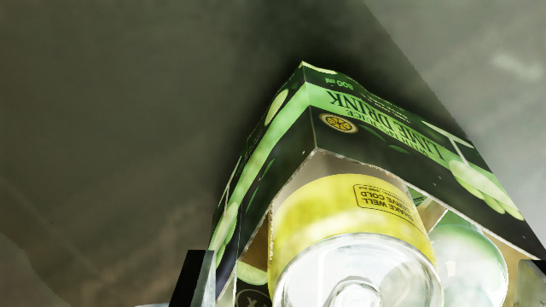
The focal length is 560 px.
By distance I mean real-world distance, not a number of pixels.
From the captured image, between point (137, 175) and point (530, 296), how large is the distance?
23.0 cm

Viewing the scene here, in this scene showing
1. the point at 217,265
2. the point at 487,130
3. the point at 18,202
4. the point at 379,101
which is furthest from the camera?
the point at 18,202

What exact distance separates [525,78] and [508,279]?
0.116 m

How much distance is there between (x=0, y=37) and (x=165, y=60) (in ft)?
0.278

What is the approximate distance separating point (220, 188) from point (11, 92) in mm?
125

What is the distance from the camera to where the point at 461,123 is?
310mm

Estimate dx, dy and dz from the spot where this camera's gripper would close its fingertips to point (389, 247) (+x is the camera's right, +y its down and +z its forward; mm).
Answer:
(9, -6, -2)

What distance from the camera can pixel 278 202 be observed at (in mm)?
205

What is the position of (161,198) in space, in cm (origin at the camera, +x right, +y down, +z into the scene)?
(-6.6, 2.6, 33.2)

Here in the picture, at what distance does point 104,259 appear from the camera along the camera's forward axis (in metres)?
0.352

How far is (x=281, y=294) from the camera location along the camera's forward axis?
178 millimetres

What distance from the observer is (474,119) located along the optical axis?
1.013ft

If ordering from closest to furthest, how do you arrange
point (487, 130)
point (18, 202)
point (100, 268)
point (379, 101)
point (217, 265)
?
1. point (217, 265)
2. point (379, 101)
3. point (487, 130)
4. point (18, 202)
5. point (100, 268)

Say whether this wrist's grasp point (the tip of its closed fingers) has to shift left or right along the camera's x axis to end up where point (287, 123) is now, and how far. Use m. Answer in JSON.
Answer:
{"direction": "left", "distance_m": 0.020}

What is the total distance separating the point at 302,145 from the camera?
0.675 ft

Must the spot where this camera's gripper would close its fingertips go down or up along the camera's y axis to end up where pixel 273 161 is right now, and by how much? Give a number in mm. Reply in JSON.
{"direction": "up", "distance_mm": 32}

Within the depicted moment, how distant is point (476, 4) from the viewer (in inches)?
11.06

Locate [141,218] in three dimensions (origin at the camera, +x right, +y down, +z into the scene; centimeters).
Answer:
(-7.9, 3.9, 33.8)

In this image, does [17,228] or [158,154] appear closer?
[158,154]

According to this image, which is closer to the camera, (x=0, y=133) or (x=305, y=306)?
(x=305, y=306)

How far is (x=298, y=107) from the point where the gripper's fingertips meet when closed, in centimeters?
9.1

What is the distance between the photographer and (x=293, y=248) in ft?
0.575

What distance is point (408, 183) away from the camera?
0.197m

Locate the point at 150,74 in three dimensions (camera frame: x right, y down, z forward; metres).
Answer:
(-0.065, -0.042, 0.298)

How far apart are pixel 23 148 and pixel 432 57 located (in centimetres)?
23.1

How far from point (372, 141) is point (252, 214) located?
5.5 centimetres

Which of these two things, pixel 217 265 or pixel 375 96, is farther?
pixel 375 96
